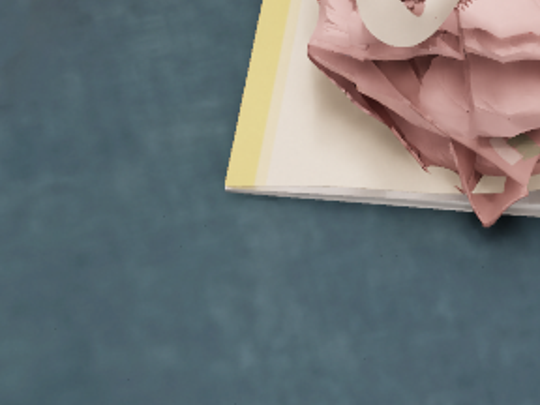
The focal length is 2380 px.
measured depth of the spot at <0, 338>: 84.1cm.
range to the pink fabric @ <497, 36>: 80.8cm.
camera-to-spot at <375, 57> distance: 85.1cm.
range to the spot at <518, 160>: 84.6cm.
